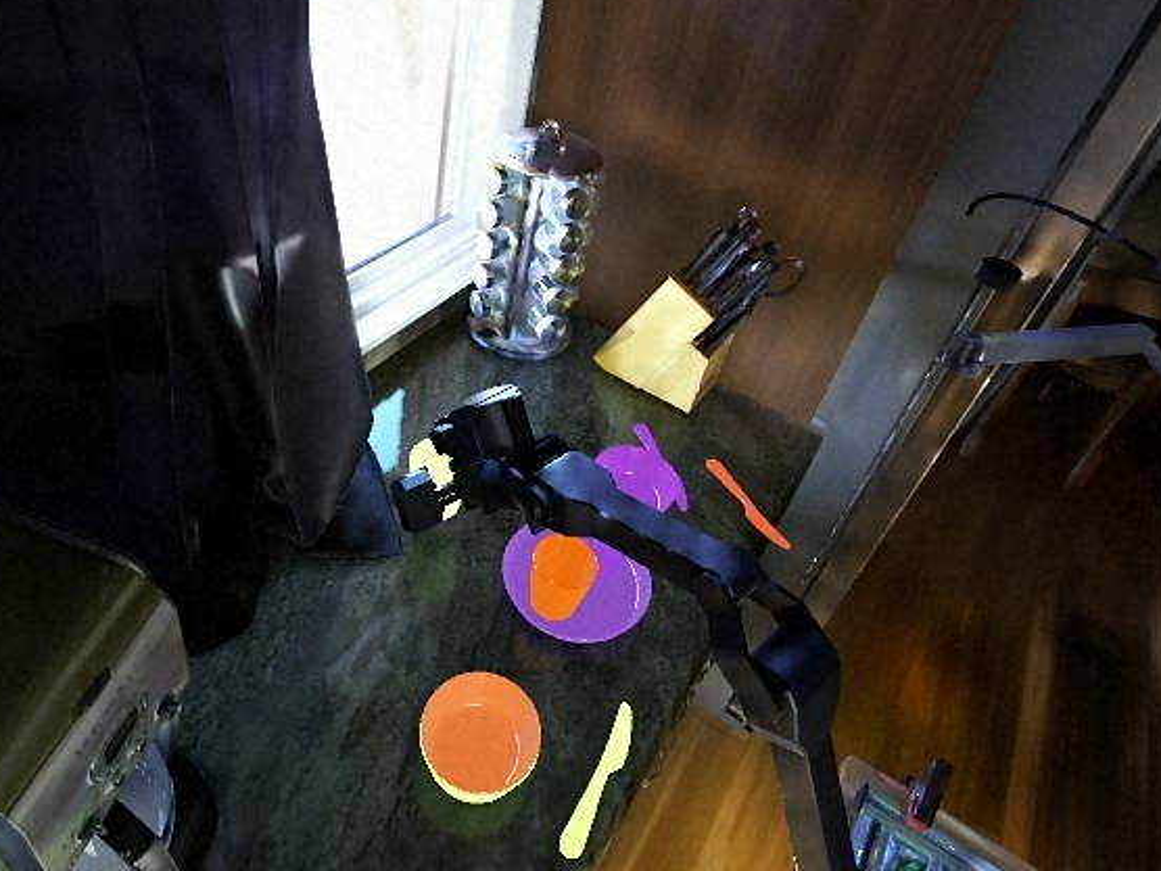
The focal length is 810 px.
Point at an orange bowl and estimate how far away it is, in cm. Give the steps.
Pixel: (460, 732)
Edge pixels: (422, 733), (540, 733)
Apparent span = 540 - 422 = 118 px
Real span ≈ 11.7 cm
Depth = focal length × real span / apparent span = 810 × 11.7 / 118 = 80.3 cm
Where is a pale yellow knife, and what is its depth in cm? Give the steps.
Pixel: (585, 813)
Edge pixels: (566, 858), (630, 715)
Apparent span = √((630 - 566)² + (858 - 715)²) = 157 px
Real span ≈ 16.3 cm
Depth = focal length × real span / apparent span = 810 × 16.3 / 157 = 84.1 cm
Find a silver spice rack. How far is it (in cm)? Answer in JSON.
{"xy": [537, 151], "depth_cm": 117.5}
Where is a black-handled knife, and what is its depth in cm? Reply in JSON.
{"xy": [746, 285], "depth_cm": 112.8}
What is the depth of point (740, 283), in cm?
118.6
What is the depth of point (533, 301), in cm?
130.3
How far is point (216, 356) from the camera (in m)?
0.830
